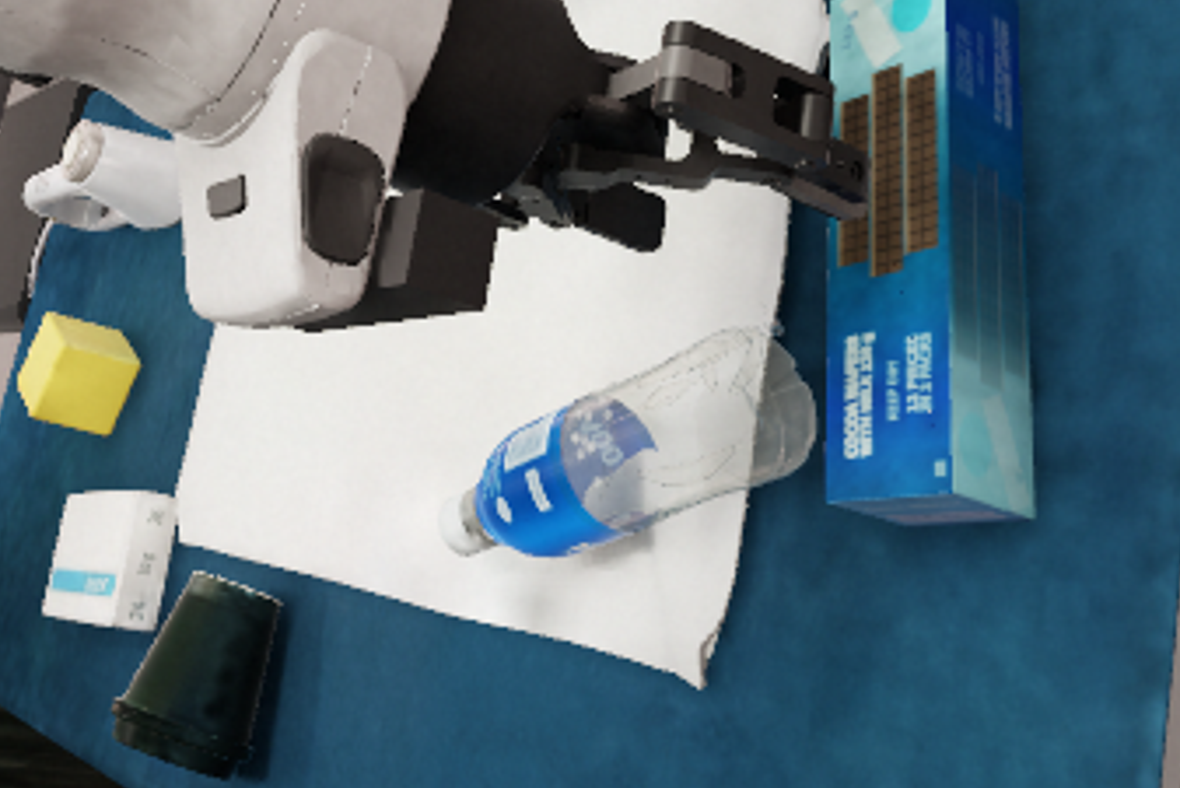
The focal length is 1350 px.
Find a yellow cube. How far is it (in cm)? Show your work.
Pixel: (82, 358)
Edges: (63, 427), (93, 322)
Size in the image = sqrt((93 - 63)**2 + (427 - 322)**2) = 109 px
True size ~ 9.4 cm
Distance = focal length * true size / size in the image = 1350 * 9.4 / 109 = 116.4 cm
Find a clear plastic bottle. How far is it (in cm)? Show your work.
Pixel: (691, 453)
Edges: (603, 389), (668, 515)
Size in the image = sqrt((668 - 603)**2 + (515 - 389)**2) = 142 px
True size ~ 5.9 cm
Distance = focal length * true size / size in the image = 1350 * 5.9 / 142 = 56.1 cm
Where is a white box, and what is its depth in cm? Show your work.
Pixel: (134, 544)
Edges: (98, 622), (124, 490)
Size in the image = sqrt((124 - 98)**2 + (622 - 490)**2) = 135 px
True size ~ 9.6 cm
Distance = focal length * true size / size in the image = 1350 * 9.6 / 135 = 96.0 cm
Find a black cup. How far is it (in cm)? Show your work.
Pixel: (211, 635)
Edges: (184, 724), (232, 581)
Size in the image = sqrt((232 - 184)**2 + (724 - 581)**2) = 151 px
True size ~ 8.5 cm
Distance = focal length * true size / size in the image = 1350 * 8.5 / 151 = 76.0 cm
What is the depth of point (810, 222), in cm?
59.6
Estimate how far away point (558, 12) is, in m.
0.384
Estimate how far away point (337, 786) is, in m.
0.753
